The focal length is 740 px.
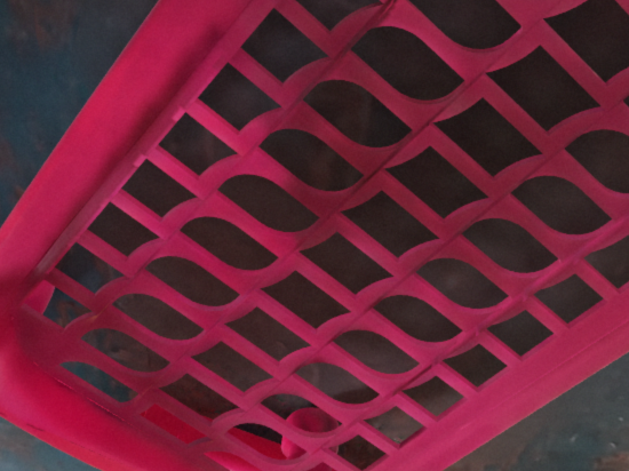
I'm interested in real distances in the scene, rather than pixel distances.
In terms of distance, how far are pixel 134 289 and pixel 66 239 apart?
1.50 inches

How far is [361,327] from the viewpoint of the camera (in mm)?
355

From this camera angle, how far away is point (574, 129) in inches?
11.01

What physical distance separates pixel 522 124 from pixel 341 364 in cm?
15.4

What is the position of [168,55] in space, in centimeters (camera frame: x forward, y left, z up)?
(29.1, 5.5, 6.9)

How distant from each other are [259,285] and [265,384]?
6.3 cm

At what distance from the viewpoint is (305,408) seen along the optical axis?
1.603 feet

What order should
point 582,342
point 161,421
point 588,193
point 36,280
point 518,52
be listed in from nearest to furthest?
point 518,52, point 588,193, point 582,342, point 36,280, point 161,421

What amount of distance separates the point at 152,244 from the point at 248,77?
97 millimetres

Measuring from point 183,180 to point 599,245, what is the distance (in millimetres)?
180

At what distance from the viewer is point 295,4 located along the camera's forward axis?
0.275 m

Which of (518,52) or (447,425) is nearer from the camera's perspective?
(518,52)

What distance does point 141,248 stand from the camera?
0.350 metres

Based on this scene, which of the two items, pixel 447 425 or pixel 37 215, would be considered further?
pixel 447 425

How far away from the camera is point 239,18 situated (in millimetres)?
275

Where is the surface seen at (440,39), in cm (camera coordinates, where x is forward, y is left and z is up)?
(27.1, -4.7, 7.3)

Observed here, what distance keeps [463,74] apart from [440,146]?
0.032 metres

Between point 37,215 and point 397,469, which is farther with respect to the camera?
point 397,469

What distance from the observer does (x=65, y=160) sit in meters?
0.324

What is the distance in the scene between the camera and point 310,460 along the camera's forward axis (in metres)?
0.410

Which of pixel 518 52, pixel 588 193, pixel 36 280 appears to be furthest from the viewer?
pixel 36 280

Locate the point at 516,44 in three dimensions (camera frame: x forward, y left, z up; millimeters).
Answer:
(266, -75, 71)

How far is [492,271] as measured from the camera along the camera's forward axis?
0.324m
